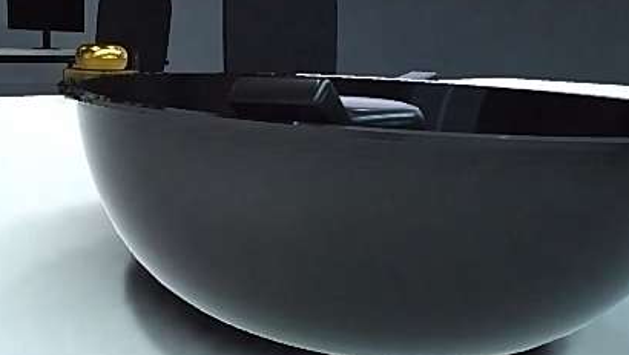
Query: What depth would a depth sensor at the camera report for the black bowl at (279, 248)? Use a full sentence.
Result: The distance between the camera and the black bowl at (279, 248) comes out to 68 millimeters.
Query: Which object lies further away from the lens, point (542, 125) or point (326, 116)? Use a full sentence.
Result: Of point (542, 125) and point (326, 116), the one farther from the camera is point (542, 125).
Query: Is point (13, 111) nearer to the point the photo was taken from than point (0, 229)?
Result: no
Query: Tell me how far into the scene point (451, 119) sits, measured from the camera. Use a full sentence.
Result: From where the picture was taken, point (451, 119) is about 165 millimeters away.
